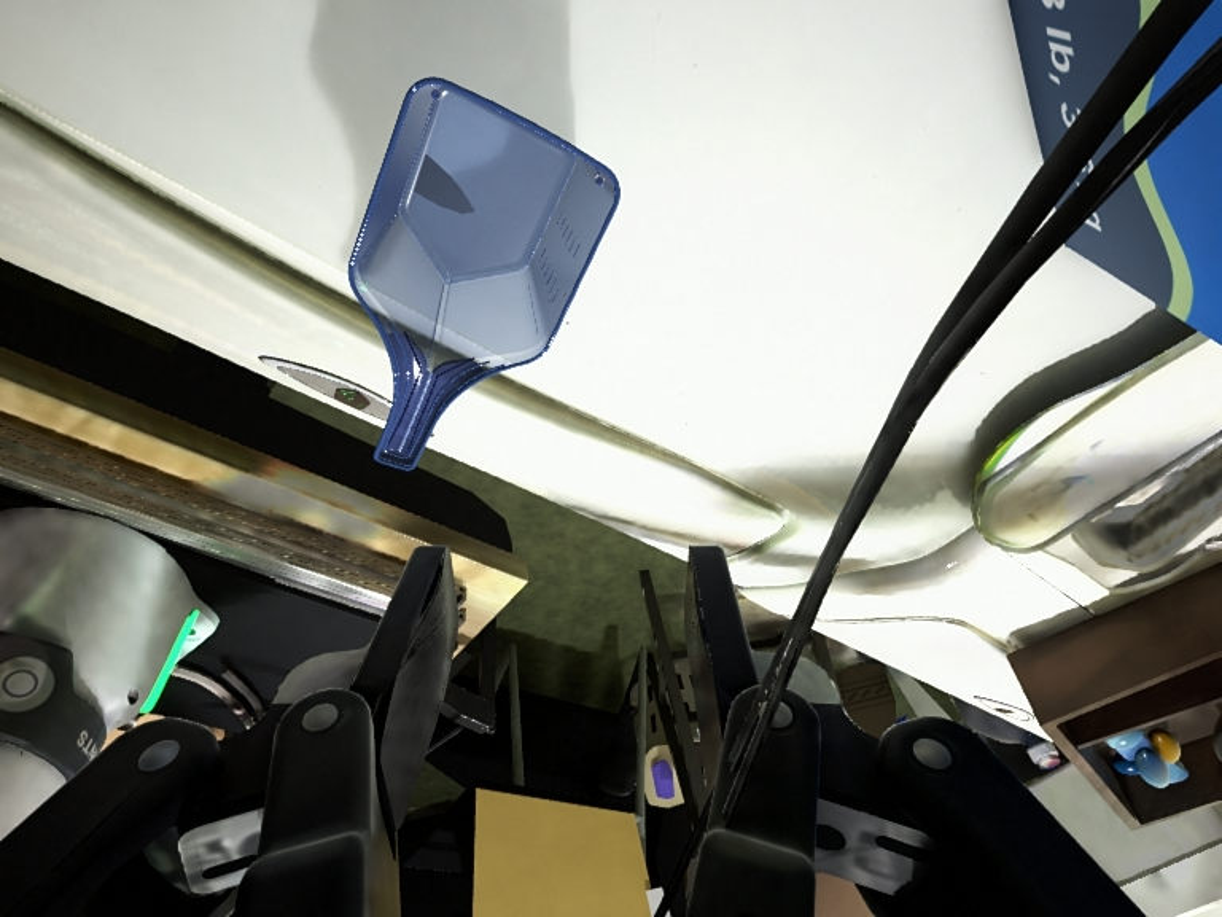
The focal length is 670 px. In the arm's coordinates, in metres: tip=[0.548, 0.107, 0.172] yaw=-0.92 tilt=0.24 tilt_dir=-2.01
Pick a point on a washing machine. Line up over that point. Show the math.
Washing machine: at (328, 347)
Where the gripper would land: (546, 297)
Gap right in the image ≈ -0.104 m
Gap up in the image ≈ -0.052 m
Image right, in the arm's axes = (cos(yaw), sin(yaw)) = (cos(-0.92), sin(-0.92)) = (0.606, -0.796)
Image up, in the arm's axes = (-sin(yaw), cos(yaw)) = (0.796, 0.606)
Move = gap right * image right + gap up * image up = -0.104 * (0.606, -0.796) + (-0.052) * (0.796, 0.606) = (-0.104, 0.051) m
New position = tip + move = (0.548, 0.107) + (-0.104, 0.051) = (0.444, 0.158) m
Length of the move = sqrt((-0.104)^2 + 0.051^2) = 0.116 m
Already lined up (within 0.02 m)? 0.116 >= 0.02, so no
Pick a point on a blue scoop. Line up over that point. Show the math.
Blue scoop: at (508, 188)
Where the gripper would land: (546, 297)
Gap right in the image ≈ -0.012 m
Gap up in the image ≈ 0.025 m
Image right, in the arm's axes = (cos(yaw), sin(yaw)) = (cos(-0.92), sin(-0.92)) = (0.606, -0.796)
Image up, in the arm's axes = (-sin(yaw), cos(yaw)) = (0.796, 0.606)
Move = gap right * image right + gap up * image up = -0.012 * (0.606, -0.796) + 0.025 * (0.796, 0.606) = (0.013, 0.025) m
New position = tip + move = (0.548, 0.107) + (0.013, 0.025) = (0.561, 0.132) m
Length of the move = sqrt(0.013^2 + 0.025^2) = 0.028 m
Already lined up (within 0.02 m)? 0.028 >= 0.02, so no
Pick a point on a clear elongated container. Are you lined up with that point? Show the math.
Clear elongated container: at (1101, 460)
Where the gripper would land: (546, 297)
Gap right in the image ≈ 0.293 m
Gap up in the image ≈ -0.122 m
Image right, in the arm's axes = (cos(yaw), sin(yaw)) = (cos(-0.92), sin(-0.92)) = (0.606, -0.796)
Image up, in the arm's axes = (-sin(yaw), cos(yaw)) = (0.796, 0.606)
Move = gap right * image right + gap up * image up = 0.293 * (0.606, -0.796) + (-0.122) * (0.796, 0.606) = (0.080, -0.307) m
New position = tip + move = (0.548, 0.107) + (0.080, -0.307) = (0.628, -0.200) m
Length of the move = sqrt(0.080^2 + (-0.307)^2) = 0.317 m
Lined up (within 0.02 m)? 0.317 >= 0.02, so no
